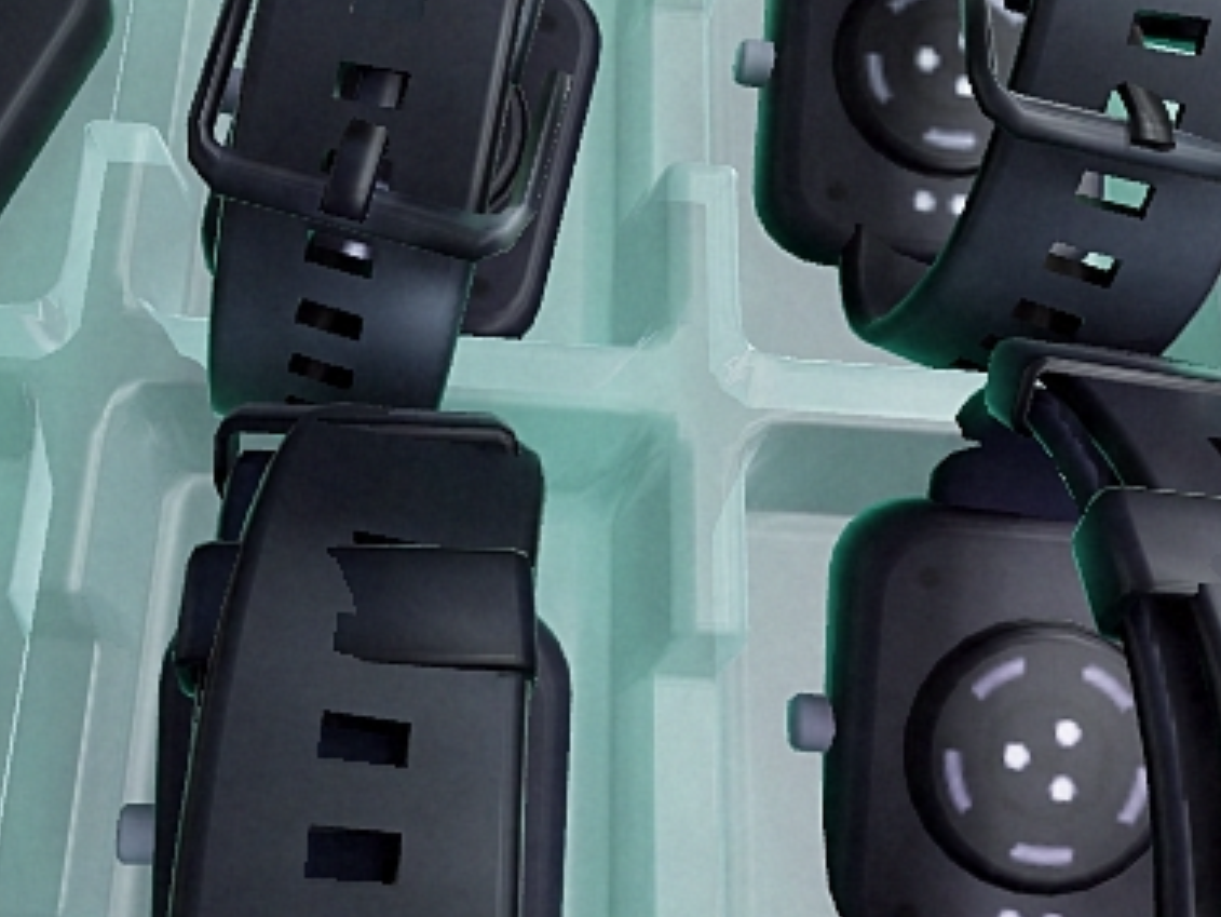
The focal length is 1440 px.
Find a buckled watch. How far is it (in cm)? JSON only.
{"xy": [419, 643], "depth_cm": 8.8}
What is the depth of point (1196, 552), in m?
0.093
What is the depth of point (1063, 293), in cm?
12.1
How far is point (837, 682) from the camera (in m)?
0.137
